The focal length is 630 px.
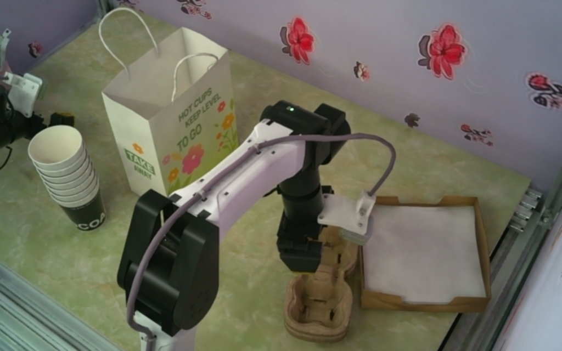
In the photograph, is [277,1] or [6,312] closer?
[6,312]

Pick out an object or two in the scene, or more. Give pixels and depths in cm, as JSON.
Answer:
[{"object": "stacked paper cup", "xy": [89, 190], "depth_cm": 110.1}, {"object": "brown box", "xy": [471, 305], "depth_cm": 102.9}, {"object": "white paper takeout bag", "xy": [191, 94], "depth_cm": 105.6}, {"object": "white paper cup", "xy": [56, 148], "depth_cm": 109.8}]

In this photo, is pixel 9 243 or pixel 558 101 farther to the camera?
pixel 9 243

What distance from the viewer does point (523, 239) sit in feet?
3.92

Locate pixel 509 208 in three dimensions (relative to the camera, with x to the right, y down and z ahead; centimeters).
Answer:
(42.9, 6.1, 118.3)

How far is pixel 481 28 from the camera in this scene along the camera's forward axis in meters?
1.07

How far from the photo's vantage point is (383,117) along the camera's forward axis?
1.35 meters

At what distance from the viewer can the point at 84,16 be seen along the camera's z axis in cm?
165.3

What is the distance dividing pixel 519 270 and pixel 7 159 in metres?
0.98

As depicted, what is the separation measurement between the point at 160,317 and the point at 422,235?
583 millimetres

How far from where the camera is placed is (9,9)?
1.46 meters

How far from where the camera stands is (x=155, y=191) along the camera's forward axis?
647 millimetres

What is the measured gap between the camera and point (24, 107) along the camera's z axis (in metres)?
1.19

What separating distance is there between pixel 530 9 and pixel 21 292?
0.99m

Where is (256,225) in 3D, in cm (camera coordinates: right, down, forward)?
(-4.7, 9.4, 118.2)

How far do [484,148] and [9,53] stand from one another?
43.77 inches

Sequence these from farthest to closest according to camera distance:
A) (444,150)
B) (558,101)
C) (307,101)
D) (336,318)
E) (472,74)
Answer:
(307,101) → (444,150) → (472,74) → (558,101) → (336,318)

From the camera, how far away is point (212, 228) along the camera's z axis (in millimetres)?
614
